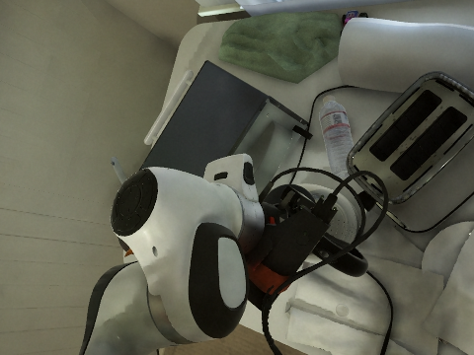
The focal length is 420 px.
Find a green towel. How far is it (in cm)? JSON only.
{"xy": [290, 50], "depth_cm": 104.5}
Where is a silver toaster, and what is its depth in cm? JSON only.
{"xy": [440, 151], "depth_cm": 63.9}
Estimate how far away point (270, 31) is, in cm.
106.8
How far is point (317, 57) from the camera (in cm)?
100.4
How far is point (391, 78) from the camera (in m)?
0.830
